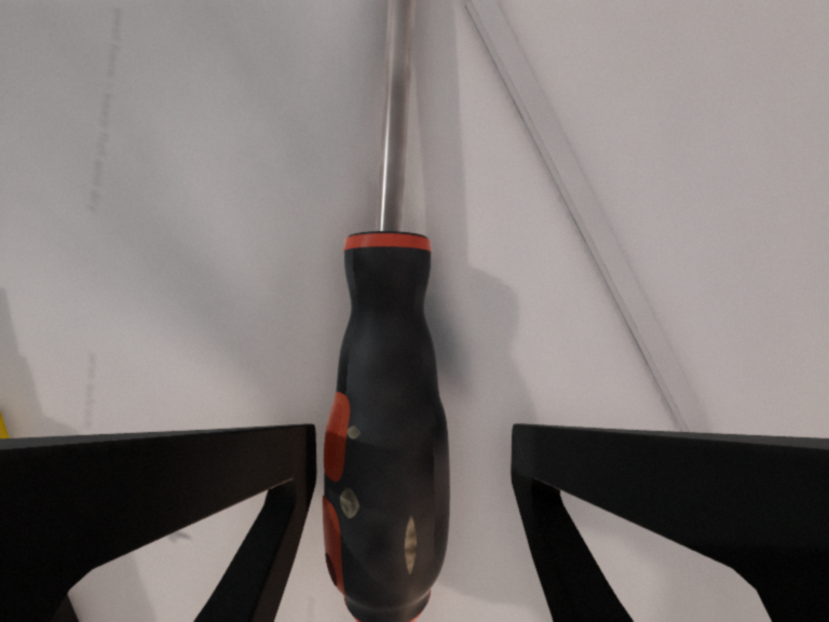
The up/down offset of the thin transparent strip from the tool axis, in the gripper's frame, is 59 millimeters up.
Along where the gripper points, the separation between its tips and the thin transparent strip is 8 millimeters.
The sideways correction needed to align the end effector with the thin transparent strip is 41 millimeters right.
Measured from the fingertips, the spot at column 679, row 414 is 71 millimeters away.
